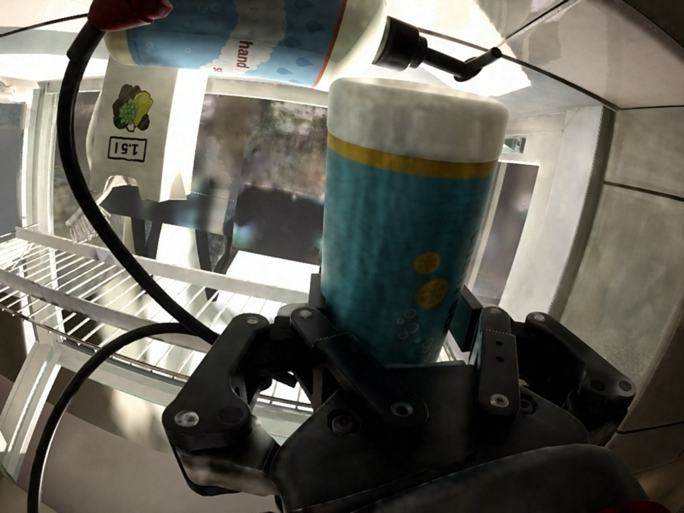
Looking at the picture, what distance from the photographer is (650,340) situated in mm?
151

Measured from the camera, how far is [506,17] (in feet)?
0.45

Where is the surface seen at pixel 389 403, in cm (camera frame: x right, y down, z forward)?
(1.1, 3.4, 7.4)

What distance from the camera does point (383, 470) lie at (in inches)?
2.54

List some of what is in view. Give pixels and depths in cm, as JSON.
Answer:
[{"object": "blue white bottle", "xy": [433, 142], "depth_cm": 8.6}]

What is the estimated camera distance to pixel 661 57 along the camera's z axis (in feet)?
0.33

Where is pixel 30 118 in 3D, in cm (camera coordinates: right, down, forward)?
(-64.4, -28.5, 46.9)

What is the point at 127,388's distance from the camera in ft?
2.17

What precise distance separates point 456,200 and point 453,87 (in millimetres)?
280

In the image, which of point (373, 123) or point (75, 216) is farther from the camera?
point (75, 216)

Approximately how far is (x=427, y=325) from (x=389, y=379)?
0.151ft

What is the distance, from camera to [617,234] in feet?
0.66

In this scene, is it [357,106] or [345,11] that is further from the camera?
[345,11]

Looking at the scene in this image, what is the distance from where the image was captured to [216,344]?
3.83 inches

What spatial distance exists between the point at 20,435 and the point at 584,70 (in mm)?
1115

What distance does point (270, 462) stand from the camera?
0.230 feet

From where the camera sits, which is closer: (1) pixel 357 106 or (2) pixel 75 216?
(1) pixel 357 106

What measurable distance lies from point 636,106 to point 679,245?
115mm
